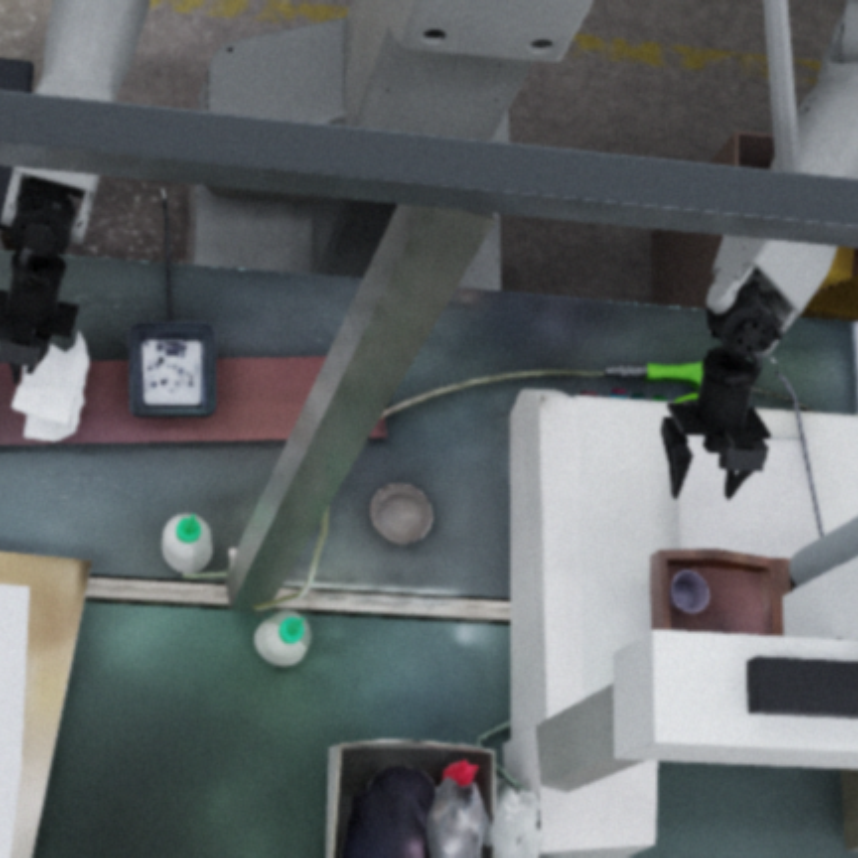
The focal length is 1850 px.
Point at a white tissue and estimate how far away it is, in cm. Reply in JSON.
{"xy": [58, 396], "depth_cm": 220.5}
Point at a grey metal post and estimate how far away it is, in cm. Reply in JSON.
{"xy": [326, 443], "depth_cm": 155.6}
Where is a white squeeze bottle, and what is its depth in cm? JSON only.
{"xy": [187, 561], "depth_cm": 219.6}
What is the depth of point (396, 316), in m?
1.26
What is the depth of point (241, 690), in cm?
223.1
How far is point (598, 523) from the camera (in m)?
2.21
